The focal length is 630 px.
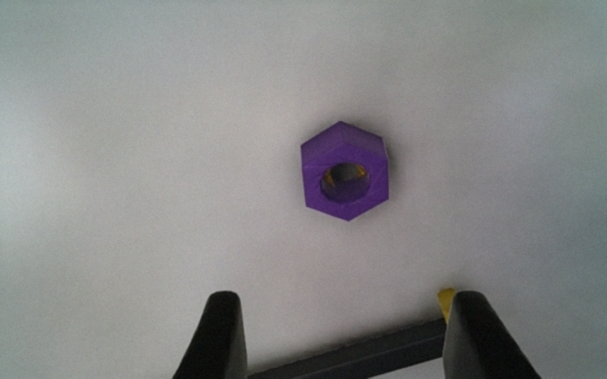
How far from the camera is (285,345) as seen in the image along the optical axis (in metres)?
0.215

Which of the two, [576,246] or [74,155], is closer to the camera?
[74,155]

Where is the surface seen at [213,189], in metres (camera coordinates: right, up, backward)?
(-0.025, 0.000, -0.176)

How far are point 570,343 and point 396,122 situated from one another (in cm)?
11.1

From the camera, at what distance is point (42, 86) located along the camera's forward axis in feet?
0.514

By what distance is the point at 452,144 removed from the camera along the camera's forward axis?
0.559 feet

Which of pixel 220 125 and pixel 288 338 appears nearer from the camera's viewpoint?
pixel 220 125

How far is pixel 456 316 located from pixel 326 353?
9.8 cm

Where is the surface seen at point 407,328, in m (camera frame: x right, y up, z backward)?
(0.034, -0.046, -0.208)

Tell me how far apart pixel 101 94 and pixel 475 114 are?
96 millimetres

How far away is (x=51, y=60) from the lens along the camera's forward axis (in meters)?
0.153

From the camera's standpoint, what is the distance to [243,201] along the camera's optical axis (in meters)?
0.179

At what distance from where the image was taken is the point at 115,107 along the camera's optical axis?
161 millimetres

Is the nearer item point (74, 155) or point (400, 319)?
point (74, 155)

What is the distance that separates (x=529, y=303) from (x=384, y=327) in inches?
1.89

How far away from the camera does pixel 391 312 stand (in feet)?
0.680

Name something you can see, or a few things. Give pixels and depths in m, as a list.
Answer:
- nut [340, 146]: 0.156 m

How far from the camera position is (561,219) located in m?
0.187
